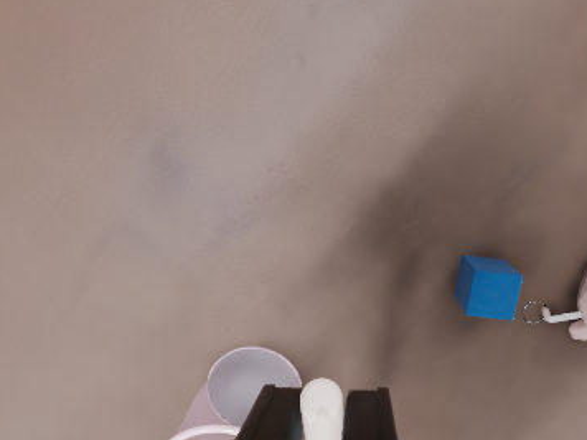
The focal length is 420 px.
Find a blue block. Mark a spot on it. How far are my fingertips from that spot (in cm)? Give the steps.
Where the fingertips would meet: at (325, 413), depth ≈ 16.1 cm
Blue block: at (500, 284), depth ≈ 29.5 cm
Ahead = object depth - fingertip depth = 29.5 - 16.1 = 13.4 cm
Right of the fingertips ≈ 11.8 cm
Down from the fingertips ≈ -2.4 cm
Total distance = √(ahead² + right² + down²) = √(13.4² + 11.8² + (-2.4)²) = 18.0 cm
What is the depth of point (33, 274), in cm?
33.6
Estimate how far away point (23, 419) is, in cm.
36.4
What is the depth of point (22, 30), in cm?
29.8
